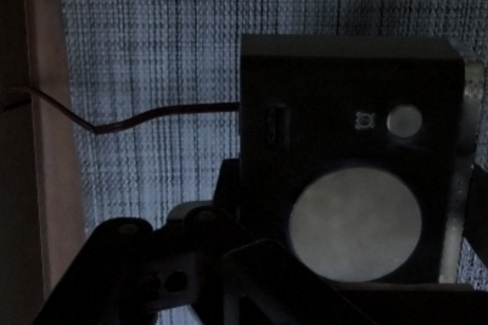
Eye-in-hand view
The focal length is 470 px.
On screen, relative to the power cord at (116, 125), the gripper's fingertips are lower.
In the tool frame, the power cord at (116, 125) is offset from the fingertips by 9 centimeters to the left, 1 centimeter up and 2 centimeters forward.
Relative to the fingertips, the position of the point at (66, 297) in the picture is lower.
